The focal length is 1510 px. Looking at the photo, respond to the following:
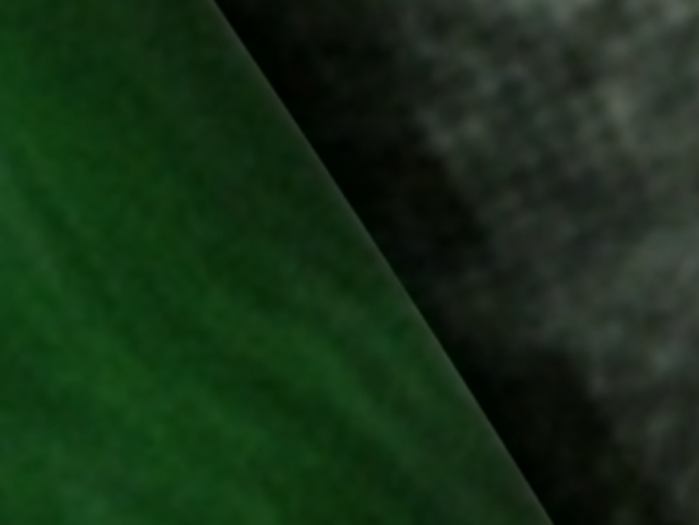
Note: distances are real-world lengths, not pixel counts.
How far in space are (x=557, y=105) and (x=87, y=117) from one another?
20mm

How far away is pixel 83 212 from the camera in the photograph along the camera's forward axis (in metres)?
0.04

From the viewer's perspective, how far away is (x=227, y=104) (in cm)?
4.5

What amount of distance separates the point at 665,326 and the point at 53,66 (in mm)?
27

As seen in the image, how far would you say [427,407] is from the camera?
0.05 meters

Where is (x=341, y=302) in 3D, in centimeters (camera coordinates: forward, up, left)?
(4.6, -0.1, 0.0)

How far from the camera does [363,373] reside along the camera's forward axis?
4.6cm

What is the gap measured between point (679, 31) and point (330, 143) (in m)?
0.01

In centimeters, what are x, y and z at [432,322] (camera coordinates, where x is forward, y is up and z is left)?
(5.7, -0.2, -0.3)

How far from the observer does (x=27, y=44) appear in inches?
1.57

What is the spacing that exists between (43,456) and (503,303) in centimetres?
2.2

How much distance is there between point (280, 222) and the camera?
45 millimetres

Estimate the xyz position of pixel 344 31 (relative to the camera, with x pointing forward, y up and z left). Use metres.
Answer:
(0.053, 0.008, 0.000)

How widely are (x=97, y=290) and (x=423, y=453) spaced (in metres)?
0.01

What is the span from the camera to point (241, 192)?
4.4cm

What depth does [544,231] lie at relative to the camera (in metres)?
0.06

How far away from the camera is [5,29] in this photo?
0.130 ft
